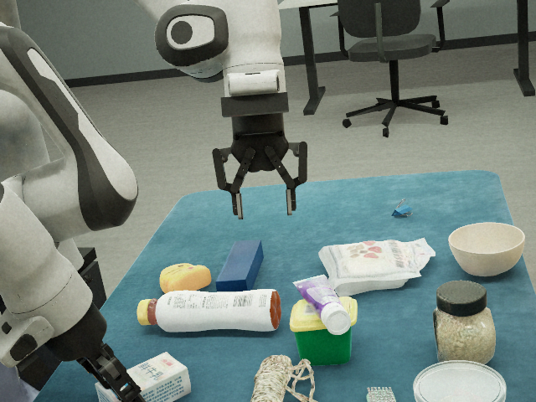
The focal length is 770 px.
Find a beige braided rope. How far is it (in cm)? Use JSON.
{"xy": [278, 373], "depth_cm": 100.1}
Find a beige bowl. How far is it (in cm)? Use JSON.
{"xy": [484, 244], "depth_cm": 128.8}
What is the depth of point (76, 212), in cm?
89.6
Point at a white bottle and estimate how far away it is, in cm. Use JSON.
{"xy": [186, 316], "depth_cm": 116.8}
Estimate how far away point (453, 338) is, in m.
0.980
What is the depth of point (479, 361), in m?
0.985
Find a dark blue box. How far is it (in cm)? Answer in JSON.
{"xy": [247, 255], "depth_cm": 134.7}
